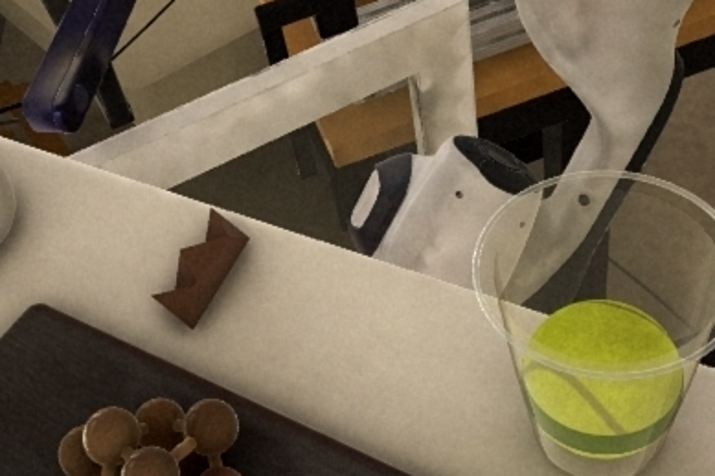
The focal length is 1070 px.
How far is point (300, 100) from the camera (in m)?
0.91
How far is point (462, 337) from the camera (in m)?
0.51
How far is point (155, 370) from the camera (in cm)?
50.7
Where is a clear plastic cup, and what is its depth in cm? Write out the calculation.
Position in the image: (581, 256)
Edge pixels: (527, 414), (666, 182)
Size in pixels = √((666 − 527)² + (414 − 182)²) = 270 px
Actual size ≈ 10.6 cm
Distance from the camera = focal length × actual size ÷ size in pixels = 1070 × 10.6 ÷ 270 = 42.0 cm
